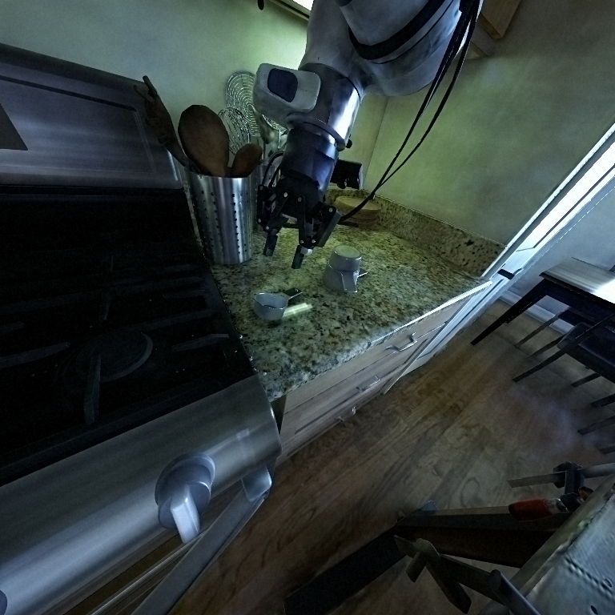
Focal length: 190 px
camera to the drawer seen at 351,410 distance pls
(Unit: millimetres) 973 mm.
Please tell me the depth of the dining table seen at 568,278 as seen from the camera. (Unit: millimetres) 1238 mm.
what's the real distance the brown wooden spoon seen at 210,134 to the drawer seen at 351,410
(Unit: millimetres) 1114 mm.
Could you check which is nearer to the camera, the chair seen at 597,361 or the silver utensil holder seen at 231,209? The silver utensil holder.
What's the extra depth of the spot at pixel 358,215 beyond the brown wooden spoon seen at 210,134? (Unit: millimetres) 396 mm.
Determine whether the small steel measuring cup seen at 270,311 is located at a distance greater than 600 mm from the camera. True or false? False.
